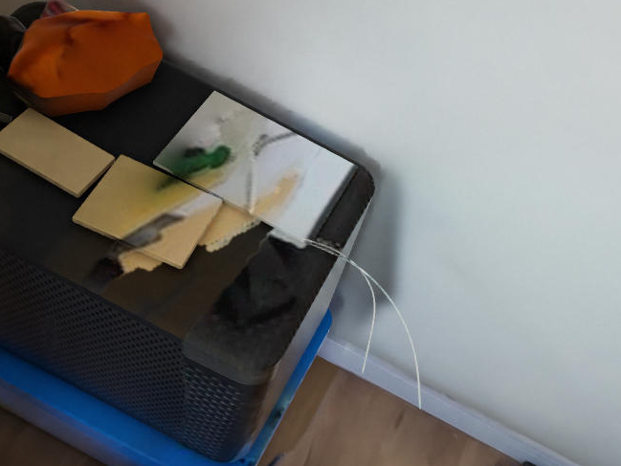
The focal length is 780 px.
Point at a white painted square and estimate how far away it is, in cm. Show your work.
Location: (237, 156)
Endpoints: (182, 126), (333, 206)
Span in the image = √((333 - 182)² + (206 - 126)²) = 171 px
Actual span ≈ 18.6 cm
Distance from the camera = focal length · actual span / span in the image = 780 · 18.6 / 171 = 84.8 cm
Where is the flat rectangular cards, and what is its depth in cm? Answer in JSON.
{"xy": [126, 198], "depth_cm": 78.4}
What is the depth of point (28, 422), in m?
1.153
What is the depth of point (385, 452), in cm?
128.4
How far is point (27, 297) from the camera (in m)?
0.812
